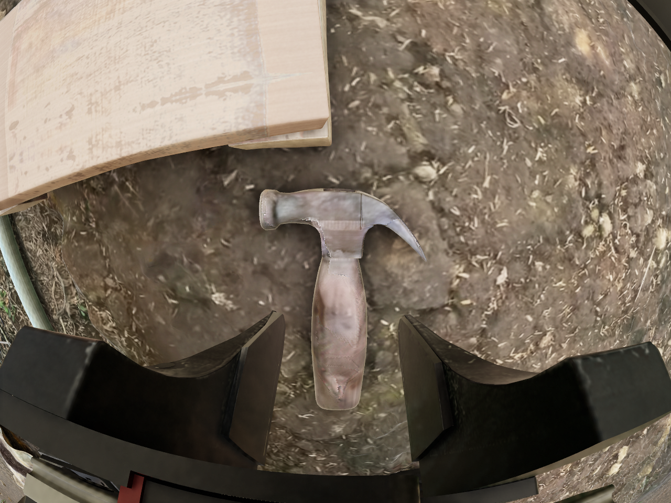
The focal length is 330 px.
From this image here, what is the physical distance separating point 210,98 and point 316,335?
164mm

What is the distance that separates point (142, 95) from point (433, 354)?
0.610ft

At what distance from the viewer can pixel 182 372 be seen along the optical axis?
67 mm

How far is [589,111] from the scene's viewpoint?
0.207 metres

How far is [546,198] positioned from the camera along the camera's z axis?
234mm

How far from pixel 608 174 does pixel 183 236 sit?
0.373 m

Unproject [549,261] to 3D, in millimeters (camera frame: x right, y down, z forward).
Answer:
(194, 9, 252)

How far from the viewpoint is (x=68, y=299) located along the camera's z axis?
27.5cm

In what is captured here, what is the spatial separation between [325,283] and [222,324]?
0.098 meters

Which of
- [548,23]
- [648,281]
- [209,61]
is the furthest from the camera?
[648,281]

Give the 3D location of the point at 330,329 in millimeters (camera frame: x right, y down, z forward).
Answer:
(-3, 53, 217)

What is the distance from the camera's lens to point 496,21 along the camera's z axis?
18.9cm

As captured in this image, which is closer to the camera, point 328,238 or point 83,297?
point 328,238

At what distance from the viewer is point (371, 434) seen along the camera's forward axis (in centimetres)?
28.8

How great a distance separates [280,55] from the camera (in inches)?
5.66

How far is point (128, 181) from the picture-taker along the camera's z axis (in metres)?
0.216

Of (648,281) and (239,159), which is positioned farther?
(648,281)
